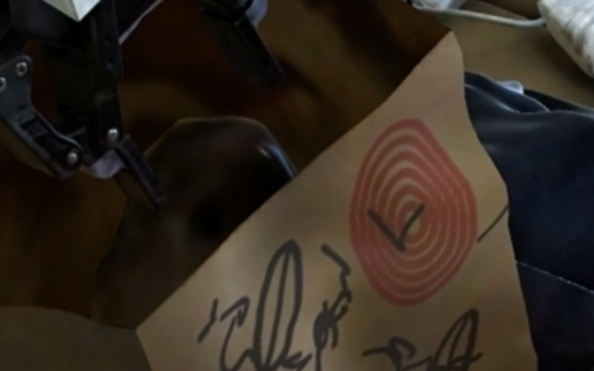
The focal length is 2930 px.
- How much larger is the depth of the surface at (x=309, y=133) than that of the surface at (x=270, y=259) (m)?
- Roughly 0.181 metres farther from the camera.
- How much larger is the depth of the white charging cable at (x=436, y=11) than that of the surface at (x=250, y=172) (m)?
- Roughly 0.494 metres farther from the camera.
- How much larger is the depth of the surface at (x=231, y=90) than that of the surface at (x=213, y=268) (m)?
- Roughly 0.254 metres farther from the camera.
